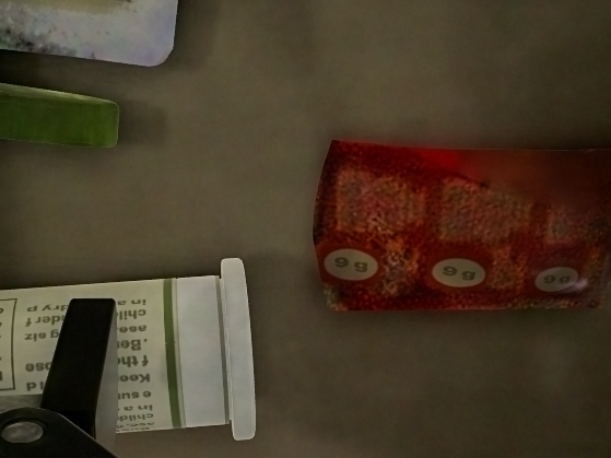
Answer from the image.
[request] In the approach direction, what's the distance between the fingertips and the red sachet?
[reply] 40 mm
[request] What's the move from fingertips to point (512,83), per gripper axis?
[reply] Right 38 mm, then up 31 mm, then forward 46 mm
[request] How far ahead of your fingertips is point (369,302), counting only the way the gripper faces?
[reply] 38 mm
